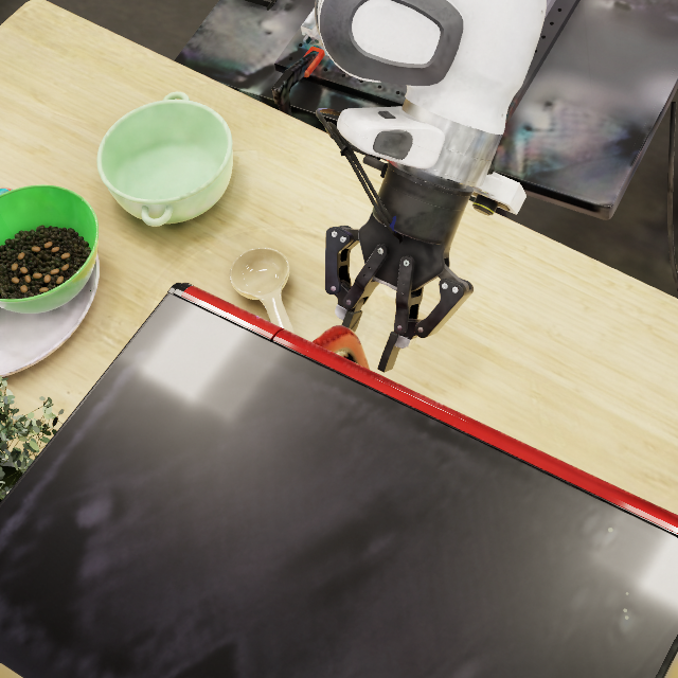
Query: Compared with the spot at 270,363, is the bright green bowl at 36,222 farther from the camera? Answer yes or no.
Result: Yes.
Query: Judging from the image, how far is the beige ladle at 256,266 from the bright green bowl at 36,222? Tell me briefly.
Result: 26 centimeters
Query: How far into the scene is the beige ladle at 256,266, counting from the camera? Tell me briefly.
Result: Around 145 centimeters.
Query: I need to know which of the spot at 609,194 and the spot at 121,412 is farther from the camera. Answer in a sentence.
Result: The spot at 609,194 is farther.
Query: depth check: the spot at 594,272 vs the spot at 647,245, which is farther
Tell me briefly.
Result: The spot at 647,245.
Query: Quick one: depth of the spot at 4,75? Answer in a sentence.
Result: I'd estimate 167 centimeters.
